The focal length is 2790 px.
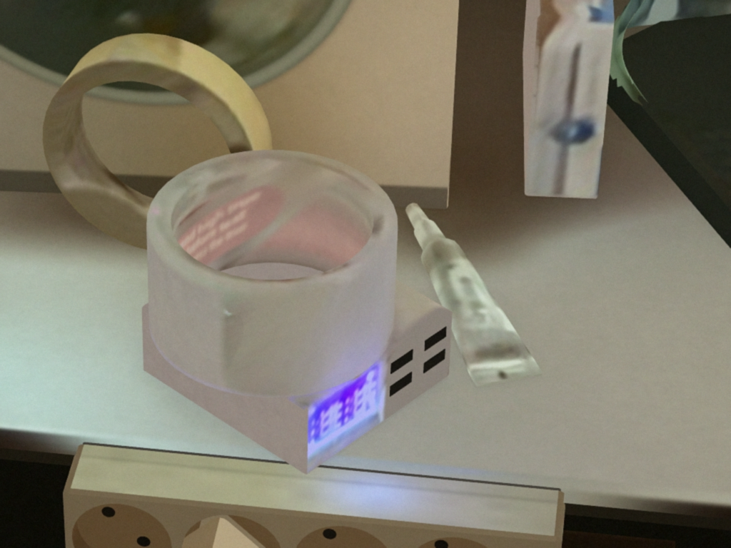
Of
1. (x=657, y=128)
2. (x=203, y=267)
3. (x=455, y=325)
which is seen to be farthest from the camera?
(x=657, y=128)

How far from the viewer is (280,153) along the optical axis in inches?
42.31

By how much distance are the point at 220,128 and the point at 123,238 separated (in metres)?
0.077

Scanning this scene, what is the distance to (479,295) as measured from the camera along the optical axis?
1124mm

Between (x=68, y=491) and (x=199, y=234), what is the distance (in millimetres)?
113

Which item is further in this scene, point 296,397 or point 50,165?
point 50,165

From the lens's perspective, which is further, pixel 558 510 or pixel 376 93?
pixel 376 93

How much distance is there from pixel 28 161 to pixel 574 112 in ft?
0.757

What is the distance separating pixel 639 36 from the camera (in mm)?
1270

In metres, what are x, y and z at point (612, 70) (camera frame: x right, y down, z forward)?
(0.107, -0.089, 1.213)

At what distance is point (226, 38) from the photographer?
1.140 metres

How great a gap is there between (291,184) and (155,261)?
0.246 ft

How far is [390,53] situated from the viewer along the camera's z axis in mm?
1141

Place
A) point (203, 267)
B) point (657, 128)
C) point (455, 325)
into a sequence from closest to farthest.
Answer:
1. point (203, 267)
2. point (455, 325)
3. point (657, 128)

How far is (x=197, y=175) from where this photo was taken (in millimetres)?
1062

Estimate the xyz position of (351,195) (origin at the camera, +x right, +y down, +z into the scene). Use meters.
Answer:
(-0.005, -0.030, 1.062)

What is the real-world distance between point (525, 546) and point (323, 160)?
0.168 metres

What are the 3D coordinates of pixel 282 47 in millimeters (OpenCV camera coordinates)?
(-34, -93, 1141)

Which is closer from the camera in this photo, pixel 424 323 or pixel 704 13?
pixel 424 323

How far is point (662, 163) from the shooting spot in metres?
1.216

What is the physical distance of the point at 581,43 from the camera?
45.26 inches

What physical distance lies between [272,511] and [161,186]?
0.671 ft

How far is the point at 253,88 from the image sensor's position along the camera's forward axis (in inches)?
45.41
